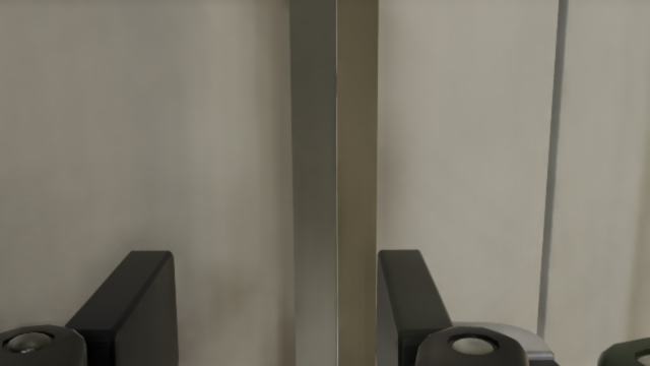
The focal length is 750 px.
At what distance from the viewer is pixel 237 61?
15.6 cm

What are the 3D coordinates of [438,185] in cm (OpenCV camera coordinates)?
(3.3, 0.1, 21.8)

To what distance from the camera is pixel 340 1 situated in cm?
13.0

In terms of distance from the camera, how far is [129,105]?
13.9cm

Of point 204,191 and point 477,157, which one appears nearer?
point 204,191

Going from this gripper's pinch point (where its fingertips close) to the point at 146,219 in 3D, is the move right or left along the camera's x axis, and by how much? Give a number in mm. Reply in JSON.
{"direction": "left", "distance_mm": 27}

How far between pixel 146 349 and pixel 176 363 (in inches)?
0.87

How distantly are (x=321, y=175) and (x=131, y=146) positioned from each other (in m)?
0.036

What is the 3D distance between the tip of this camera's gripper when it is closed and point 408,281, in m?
0.030

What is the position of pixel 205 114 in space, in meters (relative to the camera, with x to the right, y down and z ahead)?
(-0.024, -0.014, 0.152)

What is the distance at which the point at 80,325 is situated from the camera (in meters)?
0.092

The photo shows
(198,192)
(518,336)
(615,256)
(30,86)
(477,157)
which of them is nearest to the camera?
(518,336)

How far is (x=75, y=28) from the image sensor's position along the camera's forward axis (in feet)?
0.423

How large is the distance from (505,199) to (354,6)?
133 mm

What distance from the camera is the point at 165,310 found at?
11.8 cm

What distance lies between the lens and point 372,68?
13.9 cm

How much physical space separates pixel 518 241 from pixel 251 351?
0.401ft

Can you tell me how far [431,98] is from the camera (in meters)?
0.208

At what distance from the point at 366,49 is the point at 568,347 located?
21.3cm

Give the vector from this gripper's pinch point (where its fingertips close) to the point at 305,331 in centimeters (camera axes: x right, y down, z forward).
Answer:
(0.4, 0.9, 2.2)

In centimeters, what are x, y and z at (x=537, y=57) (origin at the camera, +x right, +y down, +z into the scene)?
(7.1, -4.2, 24.8)

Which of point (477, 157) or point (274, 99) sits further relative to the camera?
point (477, 157)

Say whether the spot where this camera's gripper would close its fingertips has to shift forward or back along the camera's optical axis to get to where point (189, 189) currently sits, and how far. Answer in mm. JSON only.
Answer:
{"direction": "forward", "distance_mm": 23}

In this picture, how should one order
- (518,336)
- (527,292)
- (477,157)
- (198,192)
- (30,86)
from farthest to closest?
(527,292) → (477,157) → (198,192) → (30,86) → (518,336)

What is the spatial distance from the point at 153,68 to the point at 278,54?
0.032 meters

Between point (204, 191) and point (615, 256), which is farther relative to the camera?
point (615, 256)

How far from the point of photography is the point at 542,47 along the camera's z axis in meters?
0.250
